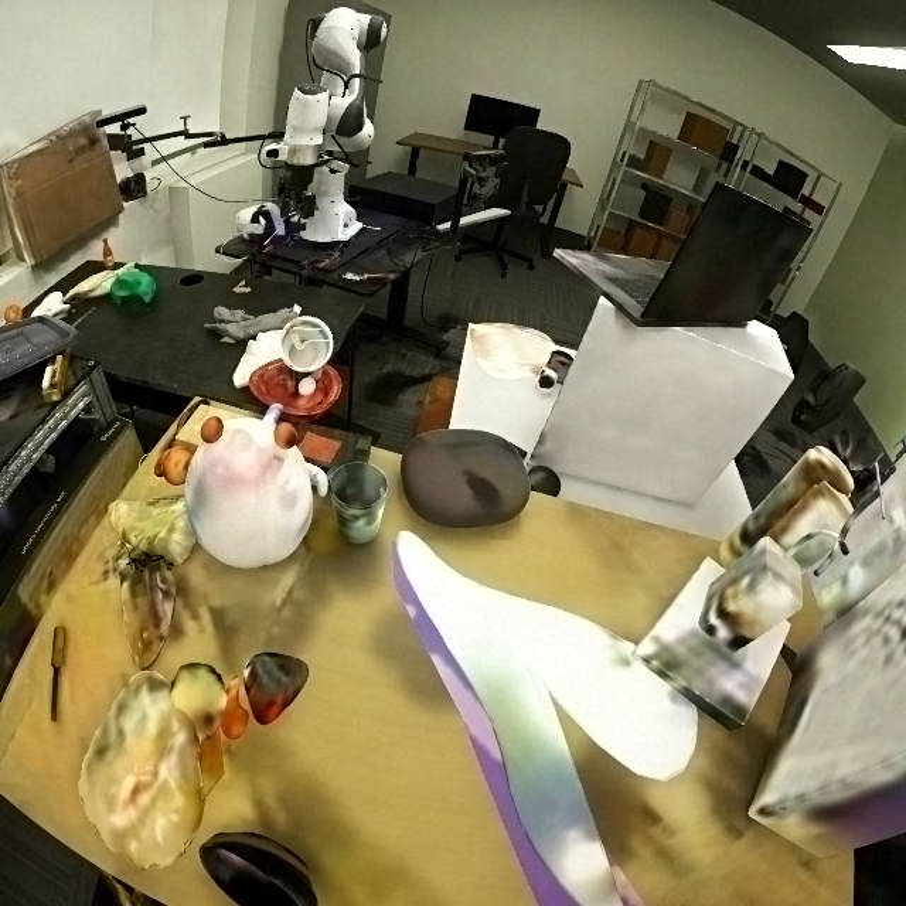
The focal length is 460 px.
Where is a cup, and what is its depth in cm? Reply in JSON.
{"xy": [353, 515], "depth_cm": 58.9}
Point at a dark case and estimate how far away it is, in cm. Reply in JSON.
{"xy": [482, 490], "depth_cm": 68.1}
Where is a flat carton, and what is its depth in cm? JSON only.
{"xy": [53, 211], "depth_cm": 107.2}
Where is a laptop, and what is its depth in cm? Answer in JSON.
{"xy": [722, 242], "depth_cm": 56.2}
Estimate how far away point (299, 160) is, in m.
0.83
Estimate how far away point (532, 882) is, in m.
0.37
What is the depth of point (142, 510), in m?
0.60
